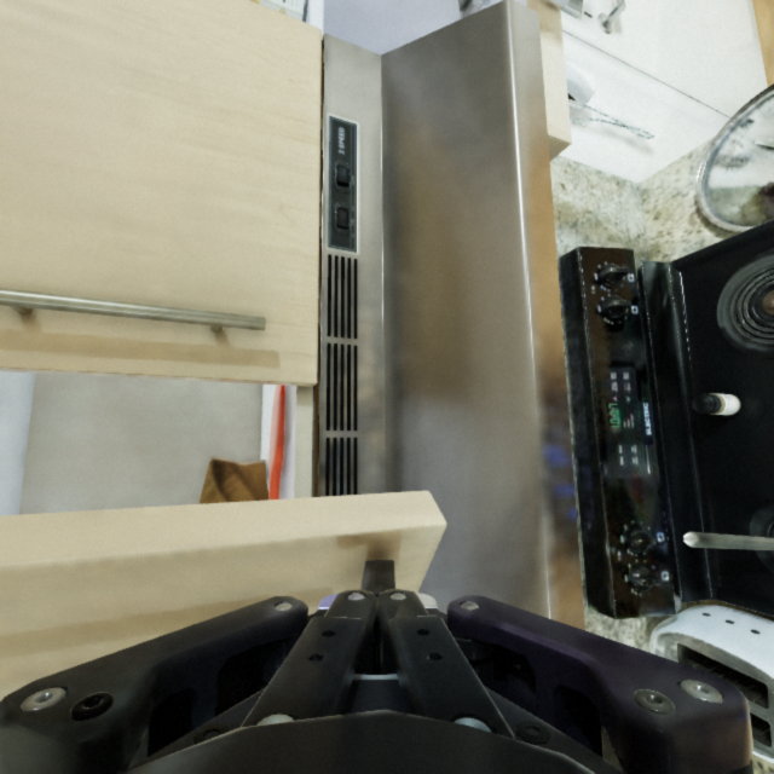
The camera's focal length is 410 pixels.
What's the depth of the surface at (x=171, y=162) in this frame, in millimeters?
348 millimetres
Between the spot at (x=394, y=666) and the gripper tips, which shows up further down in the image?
the spot at (x=394, y=666)
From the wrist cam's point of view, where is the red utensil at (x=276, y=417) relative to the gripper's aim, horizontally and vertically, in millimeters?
115 millimetres to the left; 75 millimetres up
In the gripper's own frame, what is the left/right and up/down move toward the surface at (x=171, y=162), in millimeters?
182 millimetres to the left; 288 millimetres up
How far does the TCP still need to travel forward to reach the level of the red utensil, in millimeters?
273 millimetres
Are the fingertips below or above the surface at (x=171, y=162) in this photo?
below
